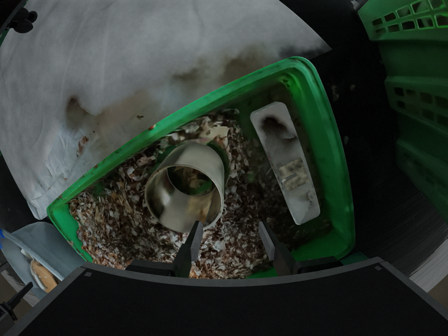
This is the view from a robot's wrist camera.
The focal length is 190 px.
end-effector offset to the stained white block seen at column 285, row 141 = 0.080 meters right, 0.086 meters up, 0.085 meters forward.
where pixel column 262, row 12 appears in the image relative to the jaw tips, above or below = Above.
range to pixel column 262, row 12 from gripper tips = 0.287 meters.
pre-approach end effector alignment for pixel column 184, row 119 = 0.054 meters left, 0.112 meters up.
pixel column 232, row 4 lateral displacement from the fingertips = 0.005 meters right.
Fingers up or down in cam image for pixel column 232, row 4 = Up.
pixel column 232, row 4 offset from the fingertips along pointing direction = 0.054 meters.
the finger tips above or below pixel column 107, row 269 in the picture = Above.
